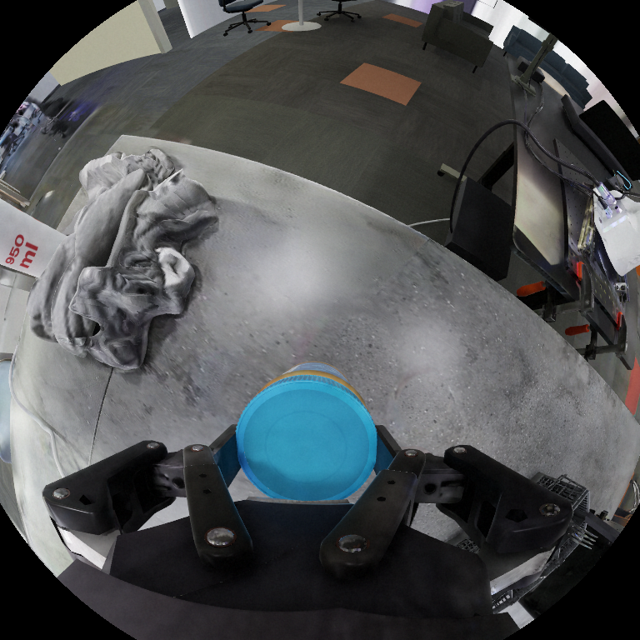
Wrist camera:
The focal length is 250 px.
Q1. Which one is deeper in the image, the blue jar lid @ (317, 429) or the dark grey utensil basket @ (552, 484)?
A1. The dark grey utensil basket

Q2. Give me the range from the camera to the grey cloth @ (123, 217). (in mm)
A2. 237 millimeters

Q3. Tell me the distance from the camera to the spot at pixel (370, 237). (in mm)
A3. 307 millimeters

